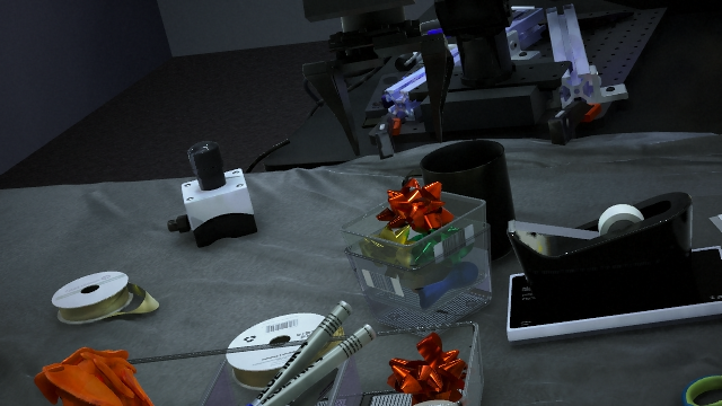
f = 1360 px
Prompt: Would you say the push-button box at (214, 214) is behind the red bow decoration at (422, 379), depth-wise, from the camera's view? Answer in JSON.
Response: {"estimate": true}

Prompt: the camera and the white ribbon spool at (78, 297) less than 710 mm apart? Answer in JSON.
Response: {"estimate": false}

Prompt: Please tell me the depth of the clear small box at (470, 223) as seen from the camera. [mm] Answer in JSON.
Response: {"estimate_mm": 1196}

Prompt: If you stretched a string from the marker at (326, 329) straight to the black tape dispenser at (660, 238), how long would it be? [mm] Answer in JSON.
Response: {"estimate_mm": 294}

